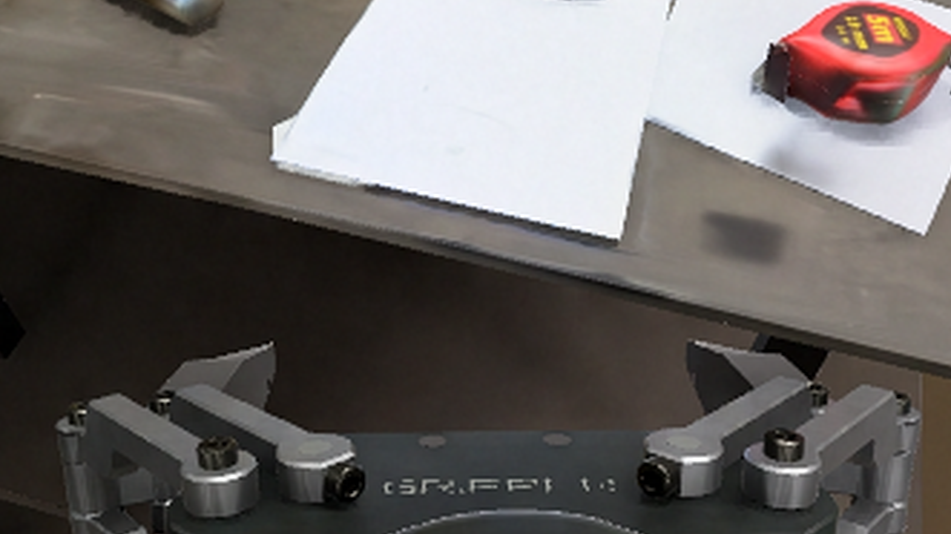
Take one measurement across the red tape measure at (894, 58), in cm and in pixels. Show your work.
Physical size ≈ 6.8 cm
Endpoints: (886, 123), (901, 5)
Size in the image = √((901 - 886)² + (123 - 5)²) = 119 px
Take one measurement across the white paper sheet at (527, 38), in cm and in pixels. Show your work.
Physical size ≈ 18.4 cm
Endpoints: (370, 1), (654, 68)
Size in the image = √((654 - 370)² + (68 - 1)²) = 292 px
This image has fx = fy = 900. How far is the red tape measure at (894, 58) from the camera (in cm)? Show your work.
Distance from the camera = focal length · physical size / size in the image = 900 · 6.8 / 119 = 51.4 cm
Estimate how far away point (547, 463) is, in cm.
13.7
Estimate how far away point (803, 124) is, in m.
0.51
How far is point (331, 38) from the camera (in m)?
0.56
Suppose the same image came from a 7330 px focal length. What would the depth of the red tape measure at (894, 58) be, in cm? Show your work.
Distance from the camera = focal length · physical size / size in the image = 7330 · 6.8 / 119 = 418.9 cm
